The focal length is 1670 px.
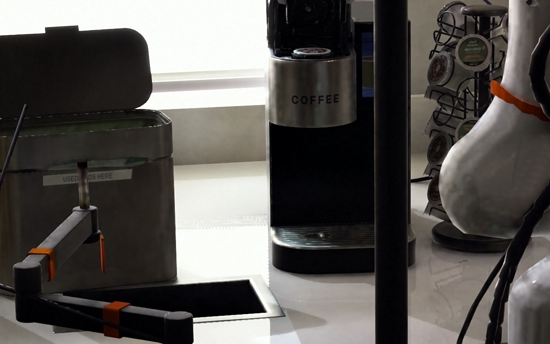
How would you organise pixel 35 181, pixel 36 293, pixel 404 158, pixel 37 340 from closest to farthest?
pixel 404 158 < pixel 36 293 < pixel 37 340 < pixel 35 181

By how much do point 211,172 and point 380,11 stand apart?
1.59m

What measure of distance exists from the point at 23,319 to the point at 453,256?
0.94 meters

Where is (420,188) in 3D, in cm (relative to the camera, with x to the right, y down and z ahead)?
(24.0, 2.7, 275.0)

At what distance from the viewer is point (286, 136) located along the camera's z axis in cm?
236.2

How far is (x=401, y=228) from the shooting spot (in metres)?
1.35

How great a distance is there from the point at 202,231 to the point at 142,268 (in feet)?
0.92

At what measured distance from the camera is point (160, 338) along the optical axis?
4.855 ft

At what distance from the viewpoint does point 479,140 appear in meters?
1.63

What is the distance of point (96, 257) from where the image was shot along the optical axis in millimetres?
2221

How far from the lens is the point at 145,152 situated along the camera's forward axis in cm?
221.1

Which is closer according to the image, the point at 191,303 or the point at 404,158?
the point at 404,158

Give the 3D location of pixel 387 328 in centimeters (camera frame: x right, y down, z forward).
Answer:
(9.2, 12.8, 137.1)

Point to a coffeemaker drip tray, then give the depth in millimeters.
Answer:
(354, 248), 2273 millimeters

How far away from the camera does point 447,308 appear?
2.13m

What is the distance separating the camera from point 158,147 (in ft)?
7.27

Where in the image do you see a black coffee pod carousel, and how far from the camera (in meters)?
[484, 80], 2.316 meters

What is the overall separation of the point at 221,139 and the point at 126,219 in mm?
744

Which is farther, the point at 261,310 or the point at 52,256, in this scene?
the point at 261,310
